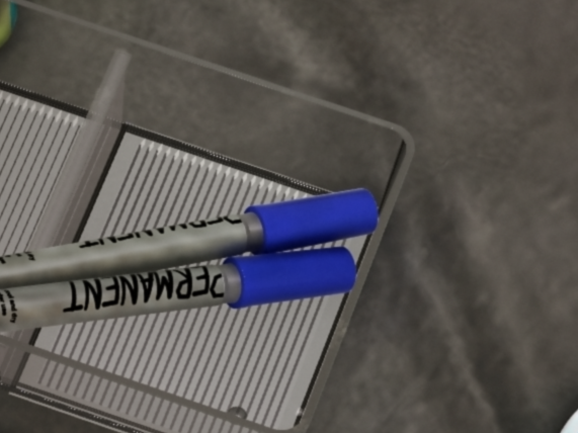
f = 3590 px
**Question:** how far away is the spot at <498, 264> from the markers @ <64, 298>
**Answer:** The distance is about 0.17 m.

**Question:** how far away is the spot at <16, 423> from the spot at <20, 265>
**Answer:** The distance is about 0.07 m.

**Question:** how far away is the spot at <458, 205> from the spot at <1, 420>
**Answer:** The distance is about 0.18 m.

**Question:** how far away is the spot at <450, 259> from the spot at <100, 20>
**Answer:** The distance is about 0.16 m.

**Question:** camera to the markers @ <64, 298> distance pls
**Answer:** Around 1.21 m.

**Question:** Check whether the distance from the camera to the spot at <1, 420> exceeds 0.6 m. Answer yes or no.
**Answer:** Yes.

